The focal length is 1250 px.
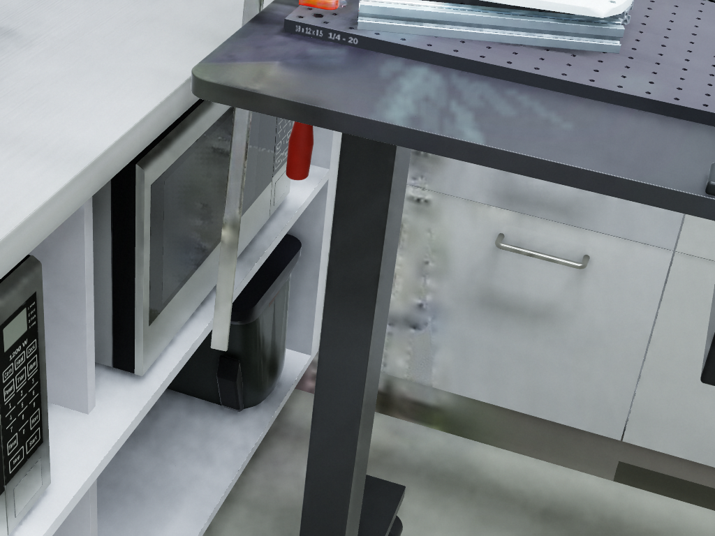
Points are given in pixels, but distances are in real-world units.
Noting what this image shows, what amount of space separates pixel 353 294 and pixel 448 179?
60.5 cm

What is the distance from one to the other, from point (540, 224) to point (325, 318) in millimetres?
628

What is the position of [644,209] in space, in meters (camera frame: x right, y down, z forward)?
(0.440, -0.089, 1.917)

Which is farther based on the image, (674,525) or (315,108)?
(674,525)

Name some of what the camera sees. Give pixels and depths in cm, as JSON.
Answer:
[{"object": "drawer", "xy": [471, 306], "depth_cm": 210.5}]

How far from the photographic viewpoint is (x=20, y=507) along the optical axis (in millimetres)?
1286

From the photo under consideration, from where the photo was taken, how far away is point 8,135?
1.149 metres

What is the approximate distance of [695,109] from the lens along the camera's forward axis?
1.093 meters

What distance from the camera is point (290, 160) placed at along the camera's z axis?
1.290 metres

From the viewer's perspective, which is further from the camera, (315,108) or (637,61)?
(637,61)

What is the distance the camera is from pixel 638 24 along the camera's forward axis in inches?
49.70

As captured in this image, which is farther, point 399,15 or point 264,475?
point 264,475

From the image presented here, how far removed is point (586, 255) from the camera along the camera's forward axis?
6.519ft

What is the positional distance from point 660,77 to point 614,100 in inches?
2.55

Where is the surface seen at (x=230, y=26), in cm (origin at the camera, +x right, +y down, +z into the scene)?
(-14.5, -27.5, 142.1)

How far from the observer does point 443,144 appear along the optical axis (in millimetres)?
1028

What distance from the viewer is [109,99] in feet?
4.044

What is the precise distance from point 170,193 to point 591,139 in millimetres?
581
